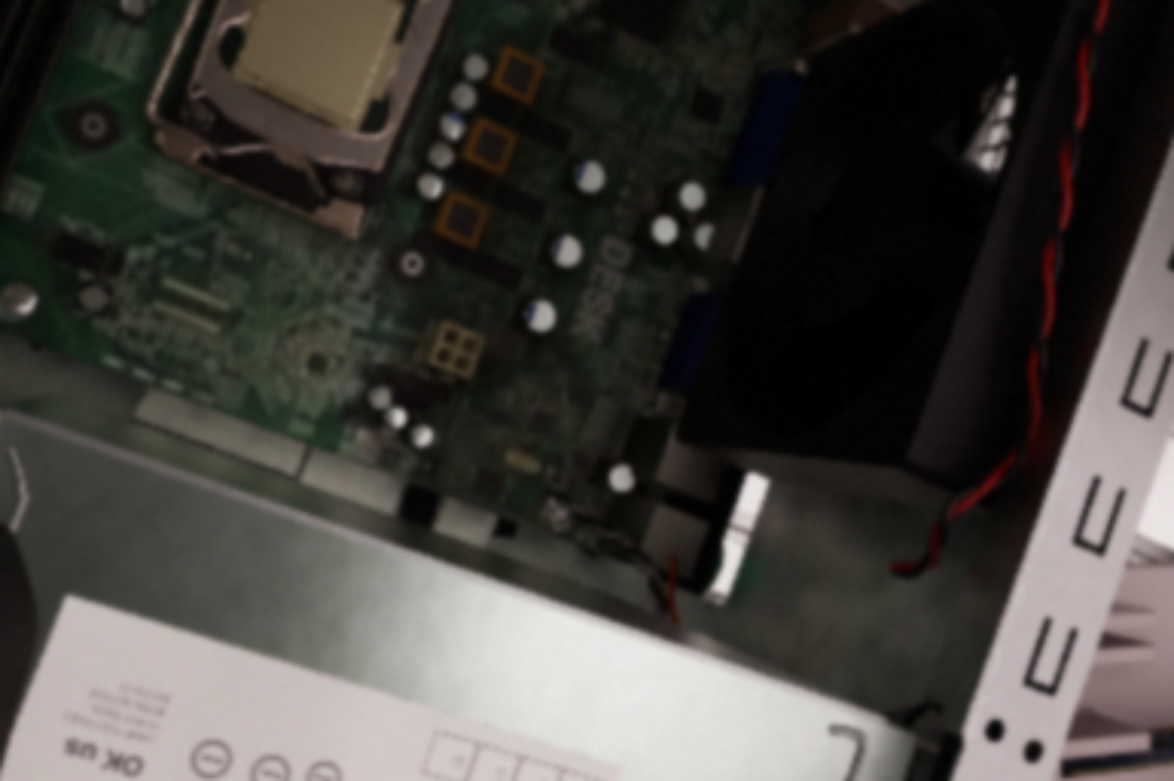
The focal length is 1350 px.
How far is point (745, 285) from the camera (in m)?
0.29
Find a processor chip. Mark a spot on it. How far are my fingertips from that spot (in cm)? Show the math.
Where the fingertips would meet: at (615, 577), depth ≈ 10.1 cm
Processor chip: at (324, 44), depth ≈ 30.2 cm
Forward = object depth - fingertip depth = 30.2 - 10.1 = 20.1 cm
Right of the fingertips ≈ -6.6 cm
Down from the fingertips ≈ -10.3 cm
Total distance = sqrt(forward^2 + right^2 + down^2) = sqrt(20.1^2 + (-6.6)^2 + (-10.3)^2) = 23.5 cm
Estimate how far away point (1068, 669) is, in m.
0.20
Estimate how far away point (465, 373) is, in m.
0.32
